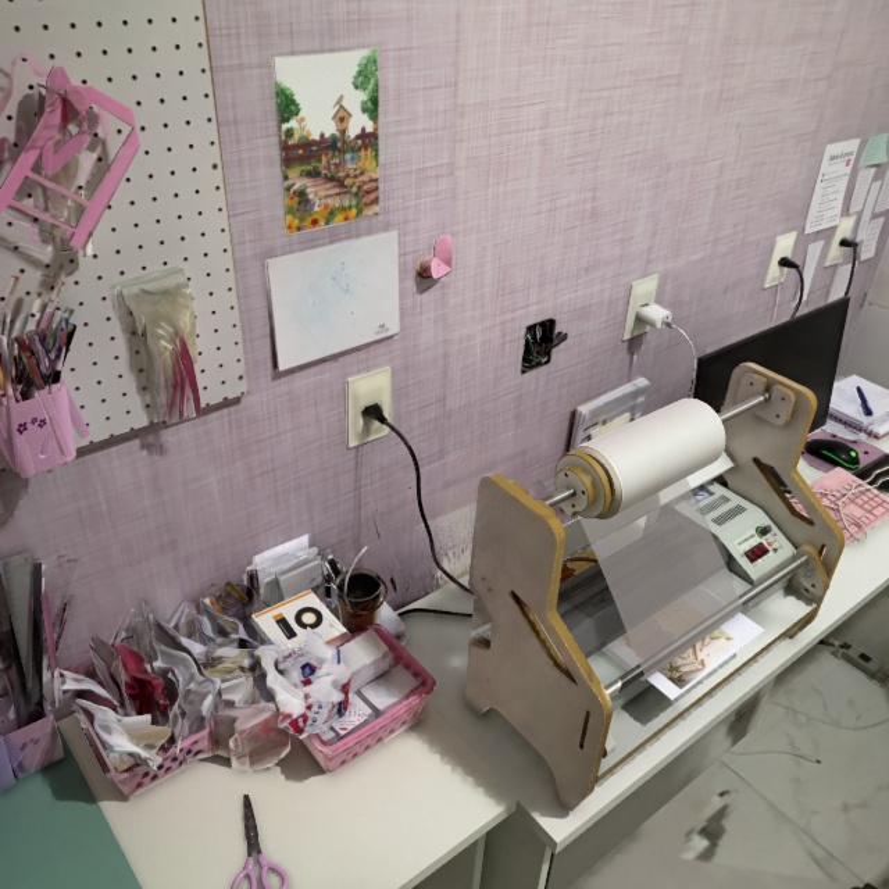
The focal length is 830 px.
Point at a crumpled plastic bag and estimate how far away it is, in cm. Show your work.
Location: (316, 709)
Edges: (295, 650), (326, 728)
Size in the image = sqrt((326 - 295)^2 + (728 - 650)^2) = 84 px
Real size: about 11.5 cm
Depth = focal length * real size / size in the image = 830 * 11.5 / 84 = 113.6 cm
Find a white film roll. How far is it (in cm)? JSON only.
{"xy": [639, 495], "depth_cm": 104.6}
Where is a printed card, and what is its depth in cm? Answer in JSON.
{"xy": [741, 627], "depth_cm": 118.5}
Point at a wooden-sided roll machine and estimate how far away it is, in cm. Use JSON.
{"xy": [502, 678], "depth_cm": 114.2}
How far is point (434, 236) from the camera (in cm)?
122.4
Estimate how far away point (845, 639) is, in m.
2.391
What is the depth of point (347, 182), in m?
1.087
